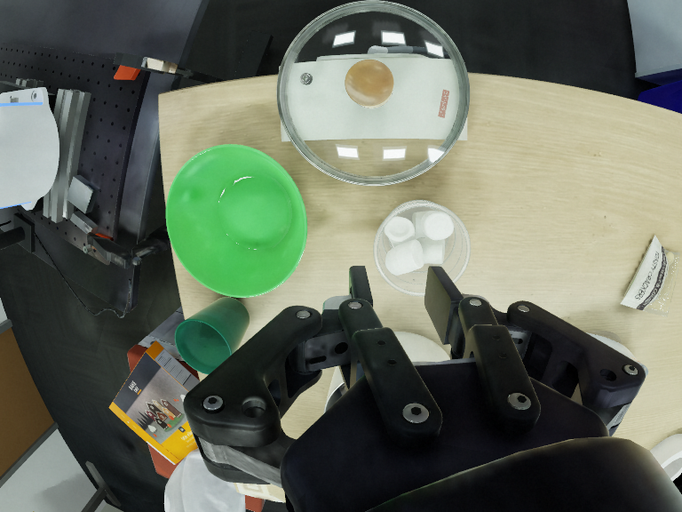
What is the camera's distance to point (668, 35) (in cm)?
58.2

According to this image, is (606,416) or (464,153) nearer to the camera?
(606,416)

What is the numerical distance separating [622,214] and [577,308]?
131 mm

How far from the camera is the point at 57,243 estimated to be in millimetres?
493

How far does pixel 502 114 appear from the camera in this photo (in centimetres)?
32.6

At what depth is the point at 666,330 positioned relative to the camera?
14.34 inches

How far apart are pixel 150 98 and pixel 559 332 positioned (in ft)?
1.637

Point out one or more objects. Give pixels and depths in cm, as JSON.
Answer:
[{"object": "glass pot lid", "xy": [379, 109], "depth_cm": 26.7}, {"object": "white marshmallow", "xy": [401, 259], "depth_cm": 33.5}, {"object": "dark green cup", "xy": [197, 342], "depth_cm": 41.0}, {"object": "green bowl", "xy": [259, 206], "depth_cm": 39.3}]

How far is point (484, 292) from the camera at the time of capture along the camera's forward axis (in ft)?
1.280

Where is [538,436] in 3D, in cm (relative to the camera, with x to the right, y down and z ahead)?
(4.6, 4.2, 6.6)

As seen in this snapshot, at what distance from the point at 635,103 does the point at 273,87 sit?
427mm

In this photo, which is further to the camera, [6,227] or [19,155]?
[6,227]

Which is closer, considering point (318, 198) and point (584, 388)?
point (584, 388)

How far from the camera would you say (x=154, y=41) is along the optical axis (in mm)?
367

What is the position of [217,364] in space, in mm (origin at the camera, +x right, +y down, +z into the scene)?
(-150, 131, 396)

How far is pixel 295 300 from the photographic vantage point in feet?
1.407

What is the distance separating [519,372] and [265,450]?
6.5 centimetres

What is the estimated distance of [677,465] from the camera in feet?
1.334
